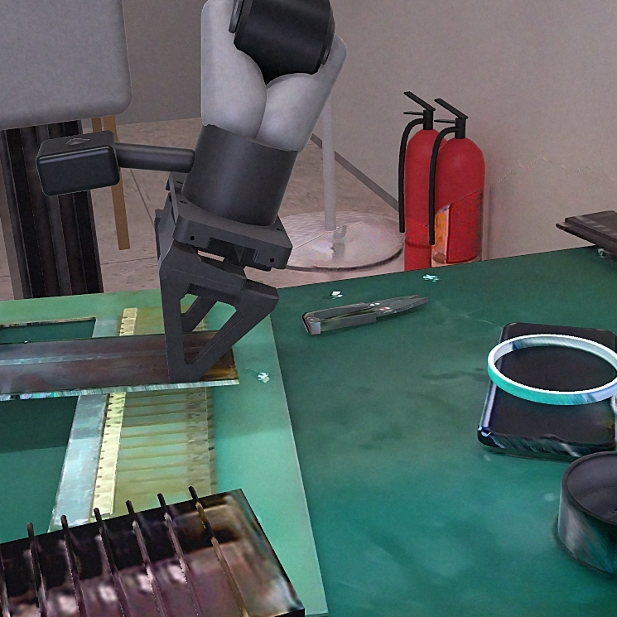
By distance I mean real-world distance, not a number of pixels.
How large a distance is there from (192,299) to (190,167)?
0.223m

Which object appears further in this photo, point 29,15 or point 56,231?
point 56,231

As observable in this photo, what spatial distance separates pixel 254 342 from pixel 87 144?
206mm

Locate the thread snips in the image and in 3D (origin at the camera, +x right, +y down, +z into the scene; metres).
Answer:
(395, 305), at (0.064, -0.002, 0.720)

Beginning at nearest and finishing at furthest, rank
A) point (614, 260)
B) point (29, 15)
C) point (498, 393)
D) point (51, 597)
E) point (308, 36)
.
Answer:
point (51, 597)
point (308, 36)
point (498, 393)
point (614, 260)
point (29, 15)

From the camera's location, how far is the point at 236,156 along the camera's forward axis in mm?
526

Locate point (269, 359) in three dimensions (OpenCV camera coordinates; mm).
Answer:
(-26, 35, 652)

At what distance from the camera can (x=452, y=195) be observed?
8.206ft

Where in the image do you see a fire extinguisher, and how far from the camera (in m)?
(454,218), 2.524 m

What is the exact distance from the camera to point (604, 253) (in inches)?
31.88

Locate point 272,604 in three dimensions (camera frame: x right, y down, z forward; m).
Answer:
(-0.012, 0.094, 0.307)

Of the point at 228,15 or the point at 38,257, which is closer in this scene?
the point at 228,15

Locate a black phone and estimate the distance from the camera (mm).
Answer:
(571, 438), 531 mm

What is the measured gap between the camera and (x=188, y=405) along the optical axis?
1.933ft

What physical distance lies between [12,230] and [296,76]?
736mm

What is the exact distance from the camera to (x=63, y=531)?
13.54 inches

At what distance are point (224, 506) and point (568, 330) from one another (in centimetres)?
37.0

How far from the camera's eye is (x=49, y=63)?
39.70 inches

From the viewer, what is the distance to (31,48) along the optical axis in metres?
0.995

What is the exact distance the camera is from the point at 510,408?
0.564 m
